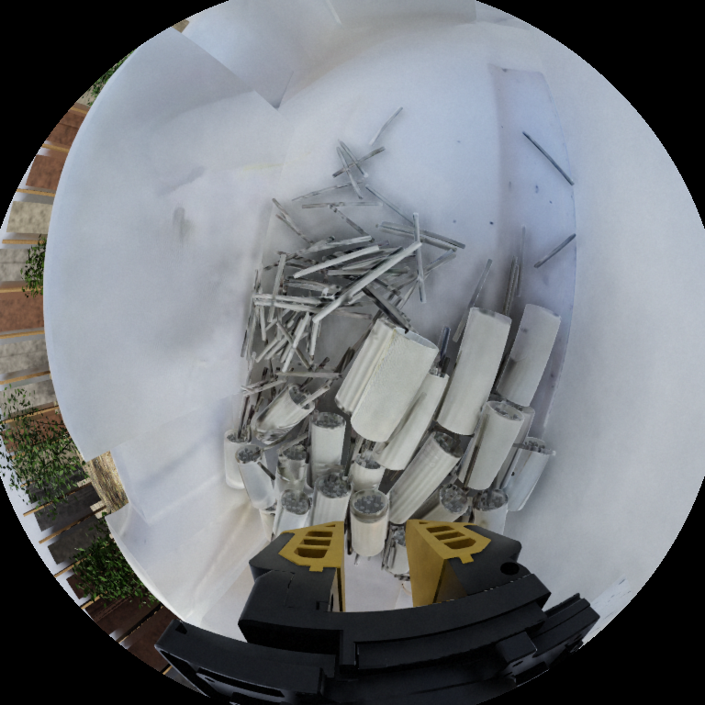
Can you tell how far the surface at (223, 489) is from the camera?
About 16.2 centimeters from the camera.
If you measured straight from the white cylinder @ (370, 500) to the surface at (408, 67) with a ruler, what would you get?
I'd say 28.3 centimeters.
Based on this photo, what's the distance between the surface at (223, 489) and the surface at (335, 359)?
approx 13.8 centimeters
